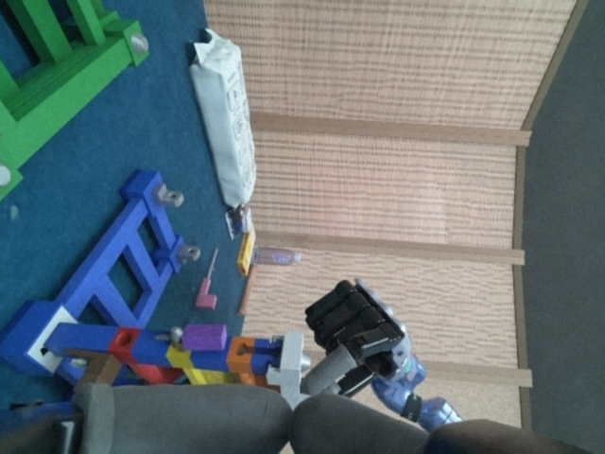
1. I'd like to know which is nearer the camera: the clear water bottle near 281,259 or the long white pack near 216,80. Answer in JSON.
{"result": "long white pack"}
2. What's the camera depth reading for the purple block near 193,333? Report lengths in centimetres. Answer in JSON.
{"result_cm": 23.7}
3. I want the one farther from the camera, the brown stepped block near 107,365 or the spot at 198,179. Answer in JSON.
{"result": "spot at 198,179"}
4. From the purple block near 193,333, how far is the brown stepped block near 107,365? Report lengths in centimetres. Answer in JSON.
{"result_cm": 6.9}
